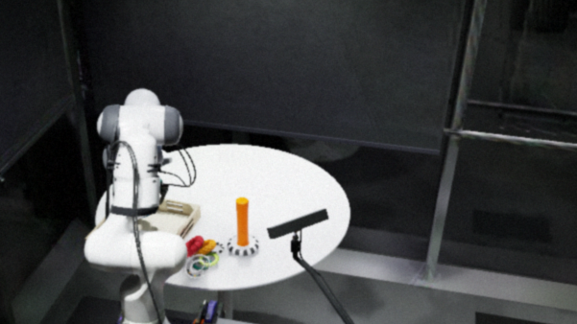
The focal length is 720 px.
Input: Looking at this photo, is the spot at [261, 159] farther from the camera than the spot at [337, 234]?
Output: yes
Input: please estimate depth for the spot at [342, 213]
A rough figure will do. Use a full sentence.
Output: Measured from the camera, the spot at [342, 213] is 2.6 meters away.
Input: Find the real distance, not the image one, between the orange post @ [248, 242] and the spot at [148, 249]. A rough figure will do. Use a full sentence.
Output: Measured in 3D, the distance from the orange post @ [248, 242] to the spot at [148, 249] is 0.7 meters.
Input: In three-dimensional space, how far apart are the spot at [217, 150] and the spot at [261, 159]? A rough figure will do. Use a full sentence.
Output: The distance from the spot at [217, 150] to the spot at [261, 159] is 0.2 meters.
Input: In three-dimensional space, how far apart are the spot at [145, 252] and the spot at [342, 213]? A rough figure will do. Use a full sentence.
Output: The spot at [145, 252] and the spot at [342, 213] are 1.0 meters apart.
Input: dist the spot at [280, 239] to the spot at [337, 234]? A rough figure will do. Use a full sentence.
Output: In the real scene, the spot at [280, 239] and the spot at [337, 234] are separated by 0.2 meters, point to point.
